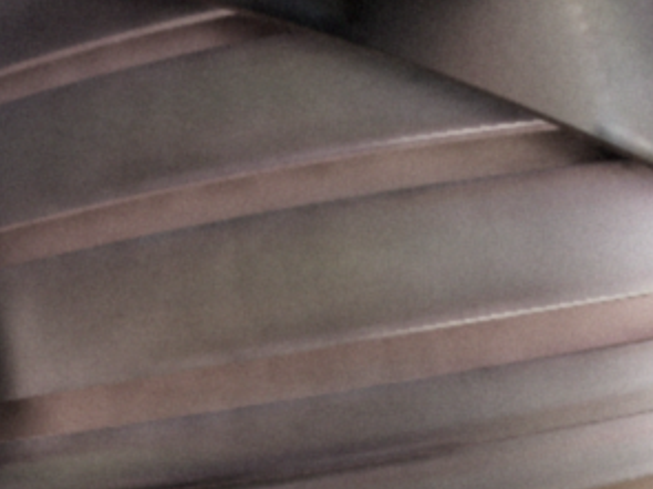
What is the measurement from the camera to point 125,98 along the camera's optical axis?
15.6 cm

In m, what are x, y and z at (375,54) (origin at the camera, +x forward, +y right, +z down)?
(0.151, 0.010, -0.042)

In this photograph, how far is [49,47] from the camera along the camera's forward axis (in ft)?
0.522

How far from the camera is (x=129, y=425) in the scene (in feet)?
0.479

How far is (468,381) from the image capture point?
14.2cm

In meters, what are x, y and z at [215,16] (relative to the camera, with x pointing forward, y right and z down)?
(0.161, -0.026, -0.055)

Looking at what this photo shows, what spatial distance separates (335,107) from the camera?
0.152 m

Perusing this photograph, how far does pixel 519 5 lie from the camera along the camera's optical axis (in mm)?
148

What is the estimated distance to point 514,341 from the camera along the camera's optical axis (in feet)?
0.493

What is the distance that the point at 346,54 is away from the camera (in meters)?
0.153

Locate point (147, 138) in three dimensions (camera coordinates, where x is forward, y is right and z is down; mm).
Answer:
(154, -40, -24)

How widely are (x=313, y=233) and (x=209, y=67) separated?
0.045m

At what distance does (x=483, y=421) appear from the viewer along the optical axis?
141mm

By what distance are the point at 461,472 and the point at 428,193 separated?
5.9 centimetres
